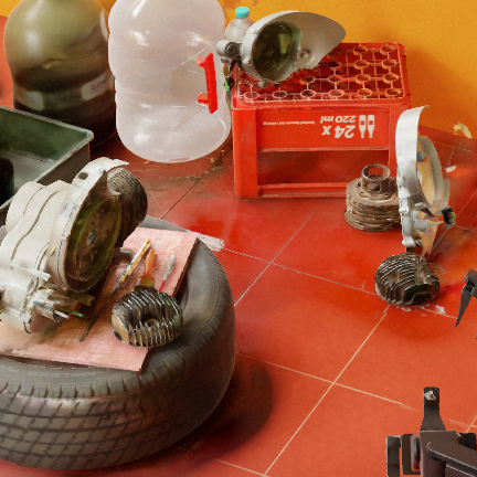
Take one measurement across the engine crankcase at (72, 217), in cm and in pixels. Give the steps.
True size ≈ 36.2 cm
Edge pixels: (7, 324), (109, 158)
Size in pixels = sqrt((109 - 7)^2 + (324 - 158)^2) = 195 px
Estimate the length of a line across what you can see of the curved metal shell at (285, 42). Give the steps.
True size ≈ 28.0 cm
Edge pixels: (228, 68), (335, 21)
Size in pixels = sqrt((335 - 228)^2 + (68 - 21)^2) = 117 px
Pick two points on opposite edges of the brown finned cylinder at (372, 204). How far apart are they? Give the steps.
True size ≈ 15.5 cm
Edge pixels: (372, 164), (372, 232)
Size in pixels = 232 - 164 = 68 px
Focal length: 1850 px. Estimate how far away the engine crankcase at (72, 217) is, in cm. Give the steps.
Distance = focal length * true size / size in pixels = 1850 * 36.2 / 195 = 343.4 cm
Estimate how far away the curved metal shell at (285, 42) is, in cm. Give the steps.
Distance = focal length * true size / size in pixels = 1850 * 28.0 / 117 = 442.7 cm
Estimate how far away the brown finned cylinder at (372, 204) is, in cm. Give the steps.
Distance = focal length * true size / size in pixels = 1850 * 15.5 / 68 = 421.7 cm
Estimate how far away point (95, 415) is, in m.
3.432
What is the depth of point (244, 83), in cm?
420.0
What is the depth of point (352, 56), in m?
4.380
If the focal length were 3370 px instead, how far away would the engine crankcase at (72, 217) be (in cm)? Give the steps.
Distance = focal length * true size / size in pixels = 3370 * 36.2 / 195 = 625.6 cm
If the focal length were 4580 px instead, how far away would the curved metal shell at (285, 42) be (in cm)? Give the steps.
Distance = focal length * true size / size in pixels = 4580 * 28.0 / 117 = 1096.1 cm
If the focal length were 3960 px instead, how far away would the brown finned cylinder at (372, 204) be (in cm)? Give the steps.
Distance = focal length * true size / size in pixels = 3960 * 15.5 / 68 = 902.6 cm
